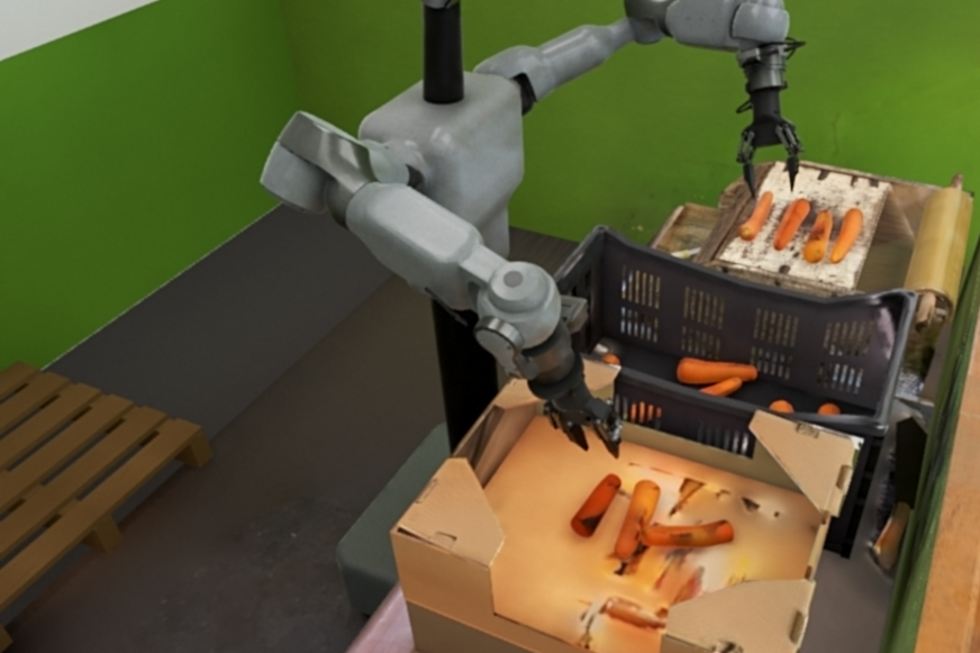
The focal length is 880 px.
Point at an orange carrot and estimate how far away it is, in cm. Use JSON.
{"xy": [696, 371], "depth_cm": 163.2}
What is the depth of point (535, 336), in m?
0.98
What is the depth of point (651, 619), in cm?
112.6
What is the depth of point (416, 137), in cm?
148.4
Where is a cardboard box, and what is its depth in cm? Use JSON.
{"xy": [447, 645], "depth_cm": 118.6}
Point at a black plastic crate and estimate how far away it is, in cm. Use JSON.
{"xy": [871, 405], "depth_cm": 159.6}
